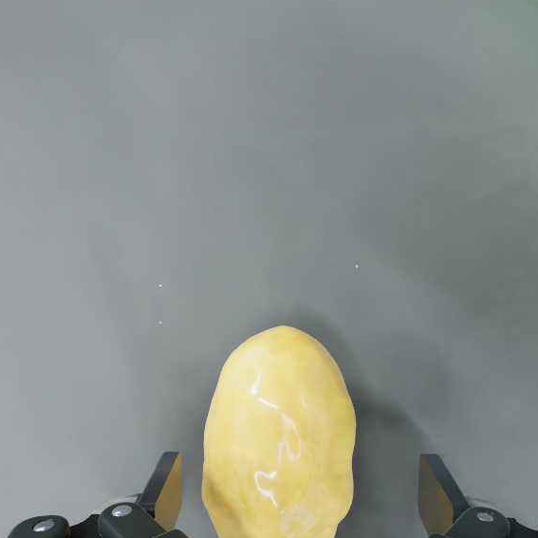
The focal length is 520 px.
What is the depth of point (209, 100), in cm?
31.0
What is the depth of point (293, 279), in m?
0.273
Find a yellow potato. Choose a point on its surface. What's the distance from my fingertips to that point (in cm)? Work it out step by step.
Where the fingertips would meet: pixel (296, 460), depth ≈ 20.2 cm
Yellow potato: pixel (281, 405), depth ≈ 17.6 cm
Ahead = object depth - fingertip depth = 17.6 - 20.2 = -2.6 cm
Right of the fingertips ≈ -0.6 cm
Down from the fingertips ≈ -2.7 cm
Straight-line distance = √(ahead² + right² + down²) = √((-2.6)² + (-0.6)² + (-2.7)²) = 3.8 cm
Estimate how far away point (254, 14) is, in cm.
33.1
